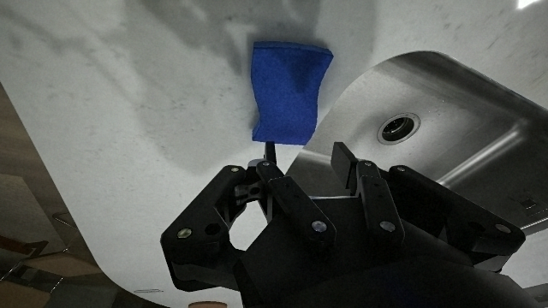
Tell me how much farther the gripper must advance to line up with the blue sponge near (293, 121). Give it in centimeters. Answer in a sentence.
In the pointing direction, the distance still to close between the jaws and the blue sponge near (293, 121) is 7.1 centimetres.
Is the spot at (241, 162) to the gripper's left or to its right? Answer in a sentence.
To grasp the spot at (241, 162), the jaws have to slide left.
With depth held fixed, what translation aligns the gripper with the spot at (226, 33), in centimeters? Answer in a sentence.
Pointing the fingers straight at the spot at (226, 33) calls for a shift of 6.5 centimetres to the left and 9.1 centimetres up.
The gripper needs to line up with the spot at (90, 33); what side-to-side move does that take, in centimeters? Answer in a sentence.
In the left-right direction, the spot at (90, 33) is displaced from the claw by 18.9 centimetres to the left.
